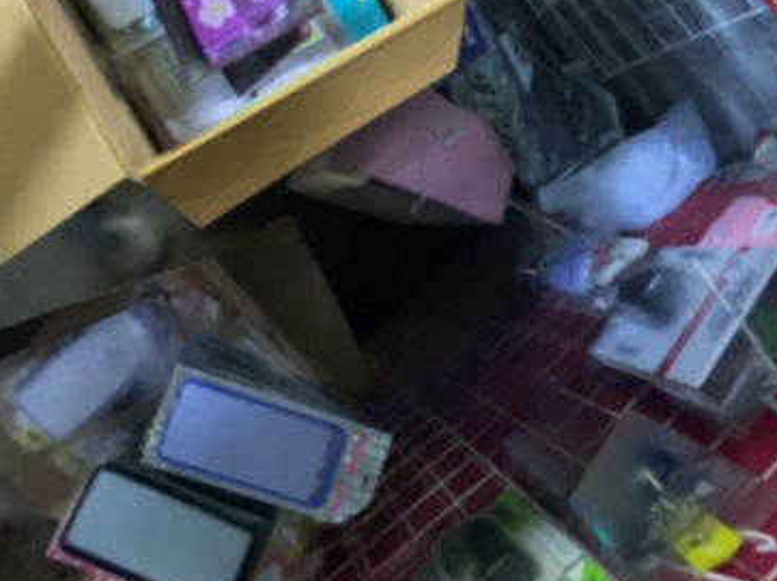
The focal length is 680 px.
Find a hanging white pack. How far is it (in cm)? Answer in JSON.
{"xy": [670, 328], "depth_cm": 55.2}
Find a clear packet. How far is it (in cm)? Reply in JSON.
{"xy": [670, 483], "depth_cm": 47.4}
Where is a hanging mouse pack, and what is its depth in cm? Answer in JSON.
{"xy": [511, 549], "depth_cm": 52.2}
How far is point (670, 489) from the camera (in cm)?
47.1
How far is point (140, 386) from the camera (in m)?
0.695
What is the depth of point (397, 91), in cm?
49.7
